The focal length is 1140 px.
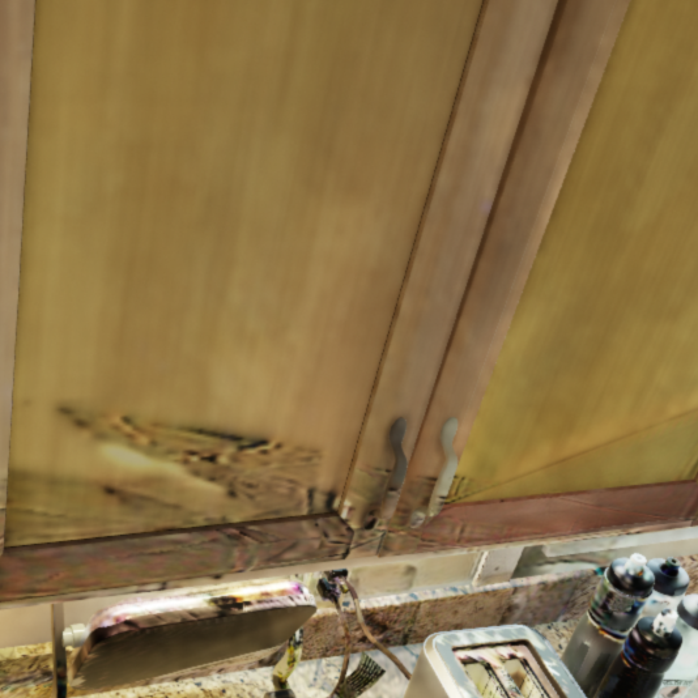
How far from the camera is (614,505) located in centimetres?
121.7

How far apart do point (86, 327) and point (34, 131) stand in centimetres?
15.6

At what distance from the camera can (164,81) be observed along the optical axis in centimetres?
76.6

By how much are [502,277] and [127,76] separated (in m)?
0.365

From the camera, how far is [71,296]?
81.8 cm

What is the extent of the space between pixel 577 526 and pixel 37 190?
69.4 cm

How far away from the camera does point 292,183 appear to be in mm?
850

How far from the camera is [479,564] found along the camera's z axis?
1.723 meters

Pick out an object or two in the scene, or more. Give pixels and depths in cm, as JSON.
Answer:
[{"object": "silver toaster", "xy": [468, 686], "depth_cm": 140.3}]

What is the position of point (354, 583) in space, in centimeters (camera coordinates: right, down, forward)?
(0.8, 34.0, 162.8)

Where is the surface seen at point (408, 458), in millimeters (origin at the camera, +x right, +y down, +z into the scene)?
(53, 101, 1049)

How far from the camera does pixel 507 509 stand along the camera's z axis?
1.151m

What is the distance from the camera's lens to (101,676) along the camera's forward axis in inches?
53.06

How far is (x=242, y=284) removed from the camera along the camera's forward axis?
87.8 cm
